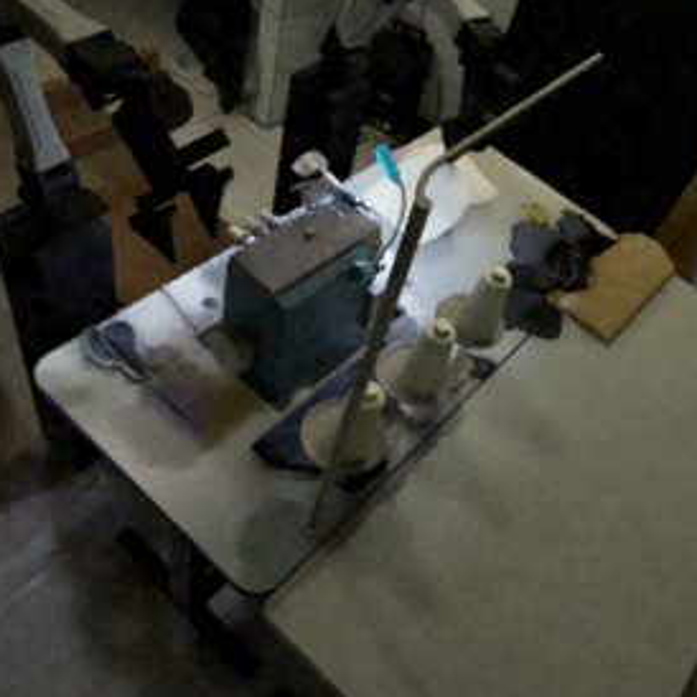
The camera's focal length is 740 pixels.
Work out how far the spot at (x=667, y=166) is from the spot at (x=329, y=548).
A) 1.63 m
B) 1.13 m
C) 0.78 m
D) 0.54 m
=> A) 1.63 m
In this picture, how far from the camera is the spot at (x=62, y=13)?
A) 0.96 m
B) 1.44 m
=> A) 0.96 m
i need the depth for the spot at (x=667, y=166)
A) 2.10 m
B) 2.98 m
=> A) 2.10 m
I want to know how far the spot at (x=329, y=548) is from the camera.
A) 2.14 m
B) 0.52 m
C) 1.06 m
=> C) 1.06 m
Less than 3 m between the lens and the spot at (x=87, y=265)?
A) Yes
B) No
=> A) Yes
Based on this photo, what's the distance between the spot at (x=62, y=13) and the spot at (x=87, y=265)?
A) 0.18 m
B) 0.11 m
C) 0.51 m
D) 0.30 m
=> C) 0.51 m
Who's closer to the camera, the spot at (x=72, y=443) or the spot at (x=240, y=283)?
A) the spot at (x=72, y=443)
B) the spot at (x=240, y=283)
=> B) the spot at (x=240, y=283)
